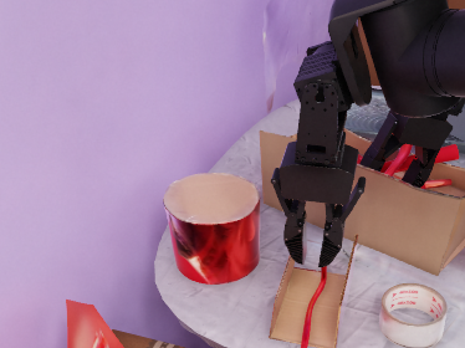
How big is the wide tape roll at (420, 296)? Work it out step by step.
Physical span ≈ 8.2 cm
Edge pixels: (380, 310), (444, 321)
Span in the image = sqrt((444 - 380)^2 + (321 - 310)^2) = 65 px
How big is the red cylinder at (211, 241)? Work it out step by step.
Physical span ≈ 17.2 cm
Edge pixels: (211, 173), (211, 284)
Span in the image = 284 - 173 = 111 px
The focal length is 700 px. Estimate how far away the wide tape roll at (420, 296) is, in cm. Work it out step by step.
Distance = focal length * physical span / span in the image = 700 * 8.2 / 65 = 88.3 cm
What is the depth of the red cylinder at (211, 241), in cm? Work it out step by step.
Distance = focal length * physical span / span in the image = 700 * 17.2 / 111 = 108.5 cm
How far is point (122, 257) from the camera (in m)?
1.13
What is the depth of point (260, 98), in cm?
146.6
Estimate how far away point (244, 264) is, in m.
1.04
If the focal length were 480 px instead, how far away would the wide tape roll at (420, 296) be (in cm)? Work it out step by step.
Distance = focal length * physical span / span in the image = 480 * 8.2 / 65 = 60.6 cm
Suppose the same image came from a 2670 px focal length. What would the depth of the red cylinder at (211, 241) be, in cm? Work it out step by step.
Distance = focal length * physical span / span in the image = 2670 * 17.2 / 111 = 413.7 cm
